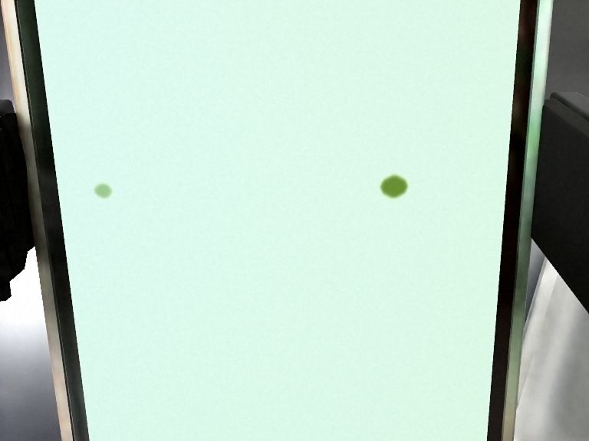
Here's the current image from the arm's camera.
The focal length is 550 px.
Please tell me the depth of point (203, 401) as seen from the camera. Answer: roughly 9.0 cm
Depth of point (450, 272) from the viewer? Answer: roughly 8.5 cm
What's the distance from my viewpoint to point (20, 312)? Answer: roughly 18.7 cm
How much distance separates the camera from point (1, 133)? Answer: roughly 7.3 cm
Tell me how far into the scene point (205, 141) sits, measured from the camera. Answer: roughly 8.0 cm
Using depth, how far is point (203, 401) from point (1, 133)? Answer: roughly 5.0 cm
